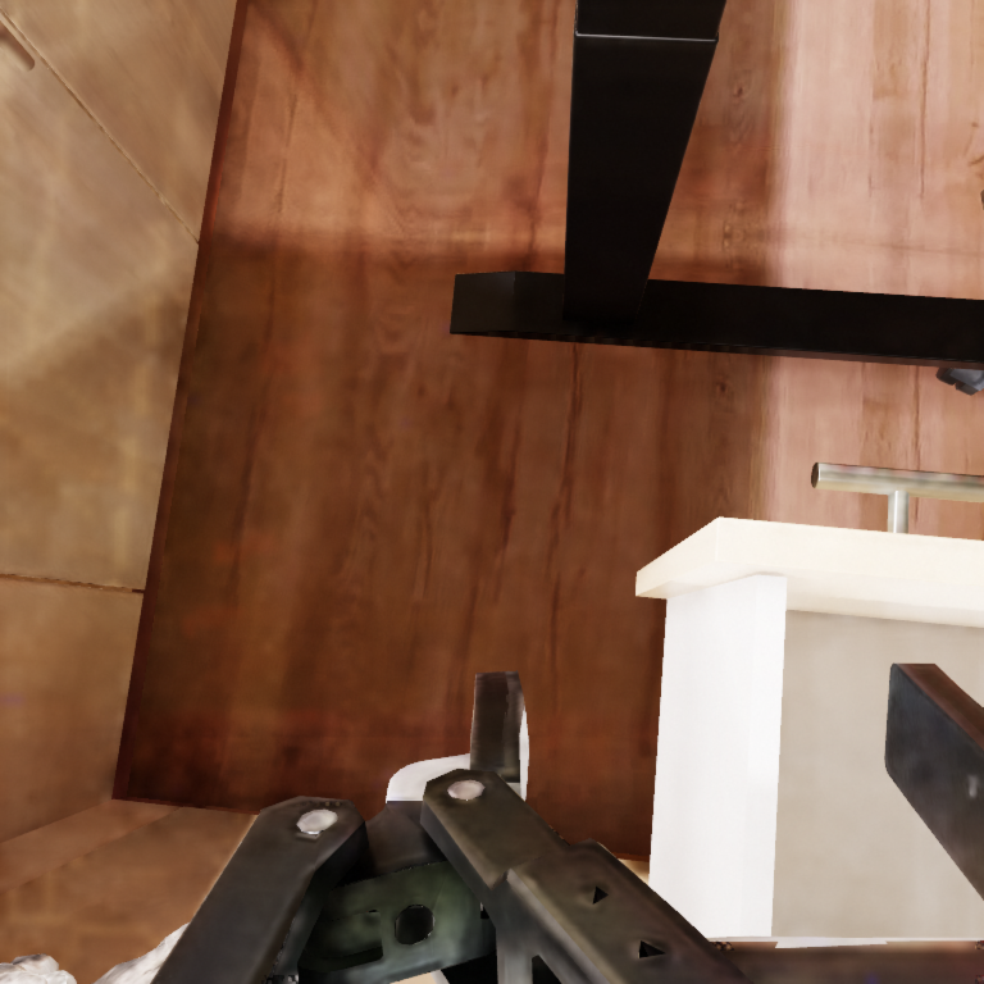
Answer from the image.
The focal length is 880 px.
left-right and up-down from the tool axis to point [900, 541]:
right: 11.8cm, down: 1.9cm
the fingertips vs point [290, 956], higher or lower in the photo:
higher
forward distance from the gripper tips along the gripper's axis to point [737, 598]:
22.6cm
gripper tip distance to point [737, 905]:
23.0cm
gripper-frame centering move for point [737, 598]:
right: 6.7cm, down: 5.9cm
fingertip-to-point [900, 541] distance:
21.8cm
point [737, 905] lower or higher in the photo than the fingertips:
lower
